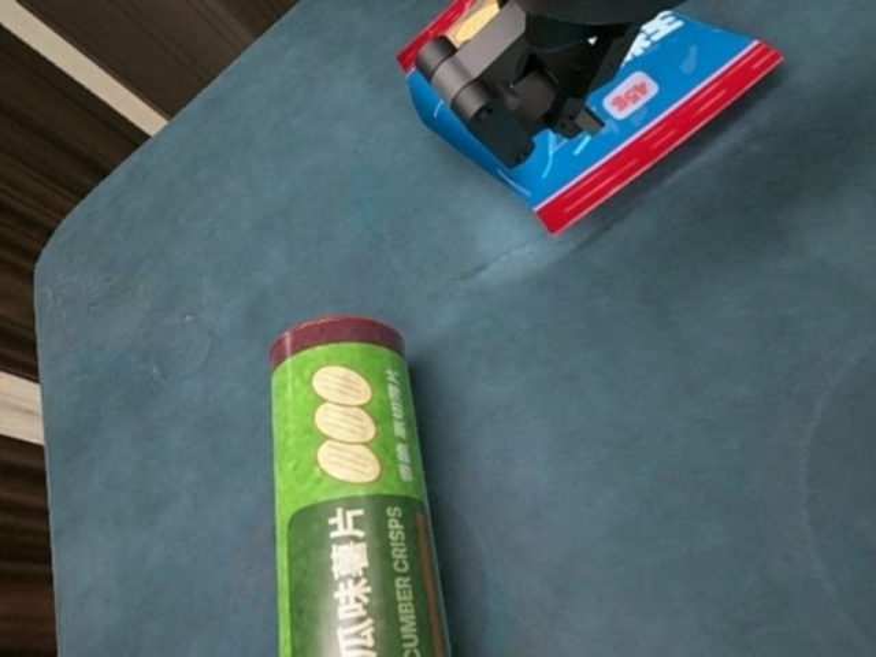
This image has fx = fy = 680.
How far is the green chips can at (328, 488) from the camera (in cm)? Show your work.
True size ~ 6.2 cm
Opposite edges: (275, 490), (425, 485)
Size in pixels = sqrt((425 - 275)**2 + (490 - 485)**2) = 150 px
Distance = focal length * true size / size in pixels = 680 * 6.2 / 150 = 28.1 cm
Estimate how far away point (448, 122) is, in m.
0.358
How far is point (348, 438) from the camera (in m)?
0.276
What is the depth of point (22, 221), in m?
0.789
